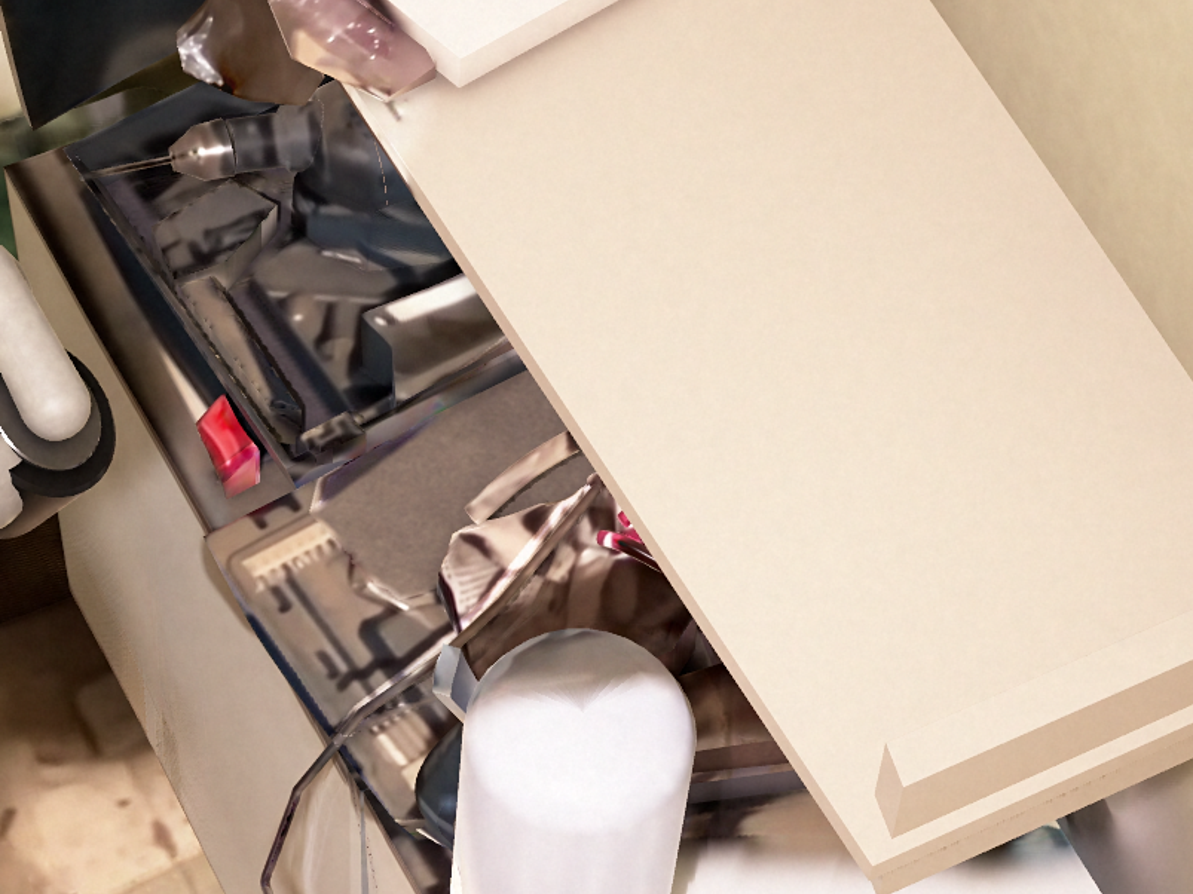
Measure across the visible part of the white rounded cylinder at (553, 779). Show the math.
Real size ≈ 12.3 cm
Edges: (459, 772), (689, 790)
Size in pixels = √((689 − 459)² + (790 − 772)²) = 231 px
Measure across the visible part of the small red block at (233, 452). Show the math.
Real size ≈ 5.6 cm
Edges: (212, 403), (248, 488)
Size in pixels = √((248 − 212)² + (488 − 403)²) = 92 px
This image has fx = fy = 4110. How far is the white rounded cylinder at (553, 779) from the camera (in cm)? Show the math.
Distance = focal length × real size ÷ size in pixels = 4110 × 12.3 ÷ 231 = 218.8 cm
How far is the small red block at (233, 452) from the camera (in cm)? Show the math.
Distance = focal length × real size ÷ size in pixels = 4110 × 5.6 ÷ 92 = 250.2 cm
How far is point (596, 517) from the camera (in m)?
2.434
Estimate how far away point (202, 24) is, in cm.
220.5
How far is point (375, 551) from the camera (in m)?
2.468
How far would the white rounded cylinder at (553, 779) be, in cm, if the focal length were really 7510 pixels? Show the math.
Distance = focal length × real size ÷ size in pixels = 7510 × 12.3 ÷ 231 = 399.9 cm
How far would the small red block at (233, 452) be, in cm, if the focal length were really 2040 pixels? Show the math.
Distance = focal length × real size ÷ size in pixels = 2040 × 5.6 ÷ 92 = 124.2 cm
